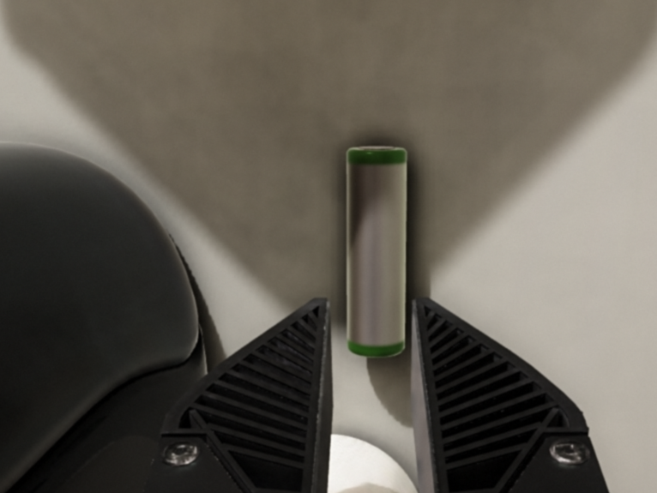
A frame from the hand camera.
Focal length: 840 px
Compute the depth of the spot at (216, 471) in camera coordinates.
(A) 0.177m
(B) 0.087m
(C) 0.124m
C
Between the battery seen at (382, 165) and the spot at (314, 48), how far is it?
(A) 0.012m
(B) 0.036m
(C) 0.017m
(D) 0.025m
B
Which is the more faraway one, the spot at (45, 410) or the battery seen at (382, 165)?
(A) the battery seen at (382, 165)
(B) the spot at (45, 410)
A
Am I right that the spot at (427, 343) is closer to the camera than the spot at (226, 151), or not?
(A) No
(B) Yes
B
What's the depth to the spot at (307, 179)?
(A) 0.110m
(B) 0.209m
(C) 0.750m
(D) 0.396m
B
